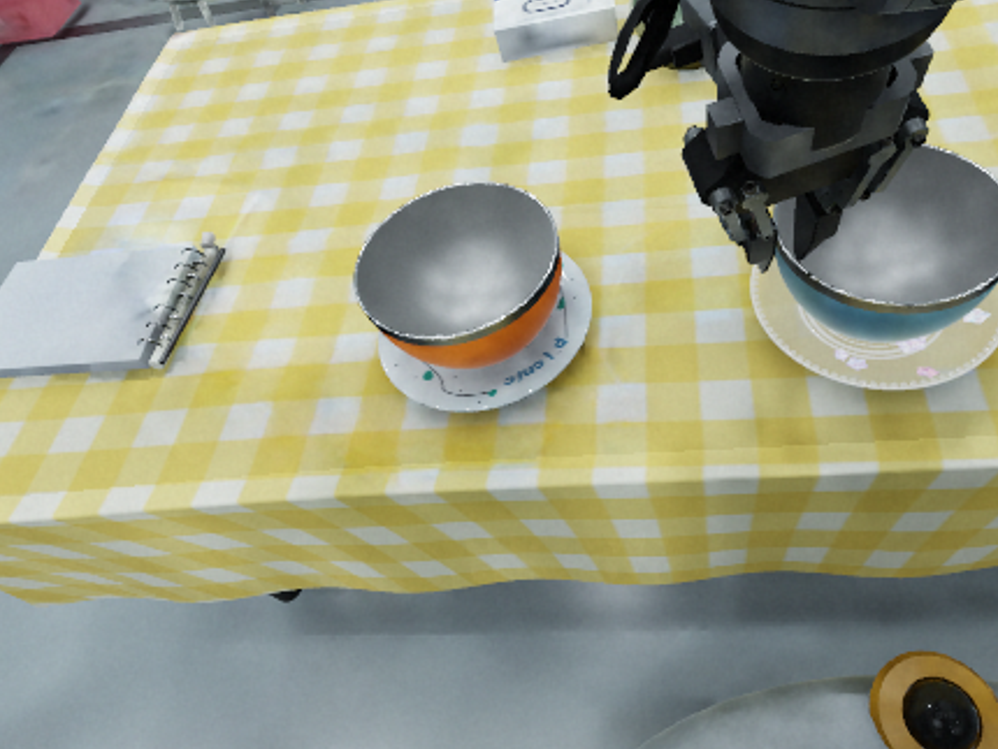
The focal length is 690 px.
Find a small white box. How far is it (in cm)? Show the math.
Location: (588, 5)
Edges: (494, 29), (614, 5)
Size in pixels = √((614 − 494)² + (29 − 5)²) = 122 px
Actual size ≈ 10.7 cm
Distance = focal length × actual size / size in pixels = 690 × 10.7 / 122 = 60.5 cm
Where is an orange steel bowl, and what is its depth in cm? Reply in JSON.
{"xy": [439, 251], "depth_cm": 45.8}
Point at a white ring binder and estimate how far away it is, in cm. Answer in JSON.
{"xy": [140, 307], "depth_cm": 50.2}
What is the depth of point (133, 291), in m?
0.513
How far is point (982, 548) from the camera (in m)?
0.437
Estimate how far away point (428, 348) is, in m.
0.378
